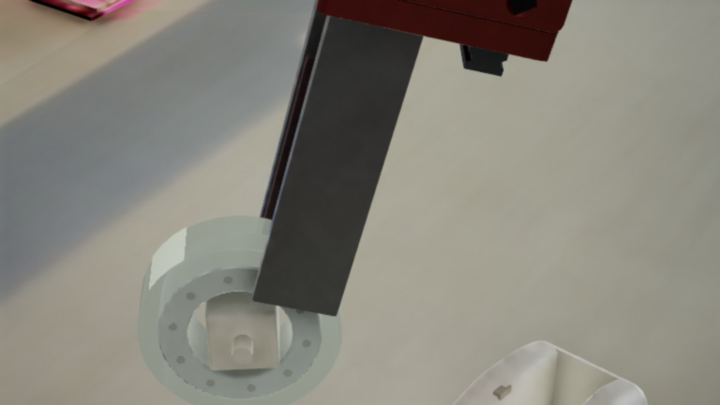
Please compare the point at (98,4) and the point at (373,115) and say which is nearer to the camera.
the point at (373,115)
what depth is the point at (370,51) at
38.5 cm
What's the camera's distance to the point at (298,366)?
44.0 cm
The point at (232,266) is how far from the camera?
42.4 cm
